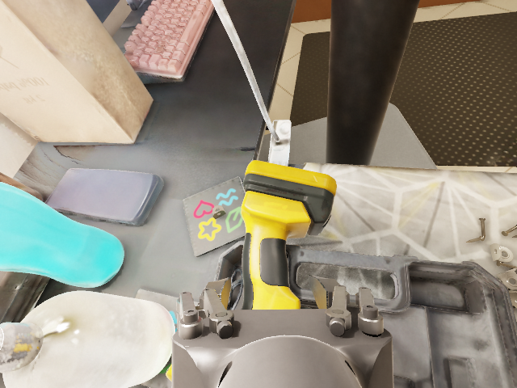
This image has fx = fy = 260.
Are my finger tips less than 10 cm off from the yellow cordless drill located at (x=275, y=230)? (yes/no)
Yes

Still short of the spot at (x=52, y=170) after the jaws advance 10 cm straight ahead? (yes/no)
Yes

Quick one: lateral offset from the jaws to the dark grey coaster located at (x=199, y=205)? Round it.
Left 9 cm

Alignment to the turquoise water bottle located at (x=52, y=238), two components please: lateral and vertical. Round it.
Left 20 cm, up 3 cm

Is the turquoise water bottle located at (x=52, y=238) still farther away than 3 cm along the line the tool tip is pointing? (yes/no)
No

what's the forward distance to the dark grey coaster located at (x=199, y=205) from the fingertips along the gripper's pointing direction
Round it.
12 cm

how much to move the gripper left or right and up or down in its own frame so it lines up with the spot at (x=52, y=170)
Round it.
Left 37 cm, up 12 cm

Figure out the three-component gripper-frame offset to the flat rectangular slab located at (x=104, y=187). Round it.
Left 24 cm, up 9 cm, forward 15 cm

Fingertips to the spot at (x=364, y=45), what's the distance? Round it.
39 cm

